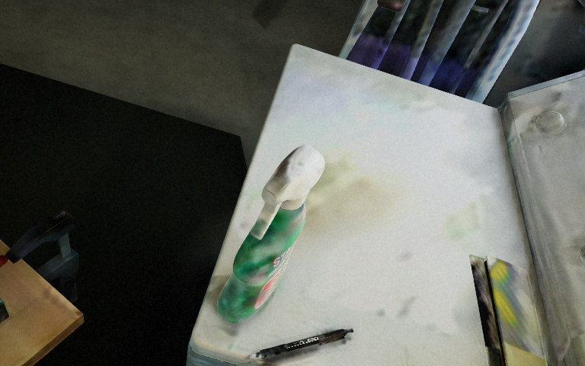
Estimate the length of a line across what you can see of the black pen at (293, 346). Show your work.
Real size ~ 14.3 cm
Endpoints: (249, 358), (353, 331)
Size in pixels = sqrt((353 - 249)**2 + (358 - 331)**2) = 107 px
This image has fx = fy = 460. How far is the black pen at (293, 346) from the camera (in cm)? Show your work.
Depth = focal length * real size / size in pixels = 460 * 14.3 / 107 = 61.5 cm
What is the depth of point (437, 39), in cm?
135.5
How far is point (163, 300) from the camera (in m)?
1.565
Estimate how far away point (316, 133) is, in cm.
85.9
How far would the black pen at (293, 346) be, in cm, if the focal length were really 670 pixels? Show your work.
Depth = focal length * real size / size in pixels = 670 * 14.3 / 107 = 89.5 cm
